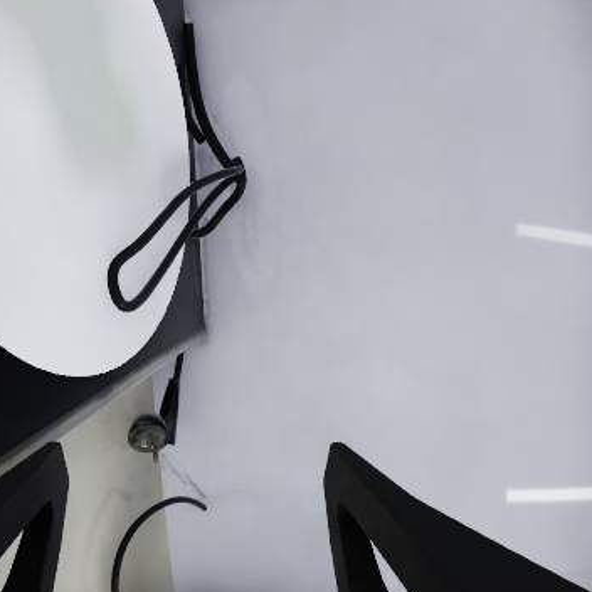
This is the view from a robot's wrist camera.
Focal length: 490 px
The scene depth at the black cord at [147, 513] is 37 cm.
The distance from the camera to pixel [46, 37] is 20 cm.
Looking through the camera, pixel [372, 527] is about 8 cm away.
Measured from the camera, pixel [69, 407] is 22 cm away.
Looking at pixel [52, 19] and pixel [103, 47], the one further back is pixel [103, 47].
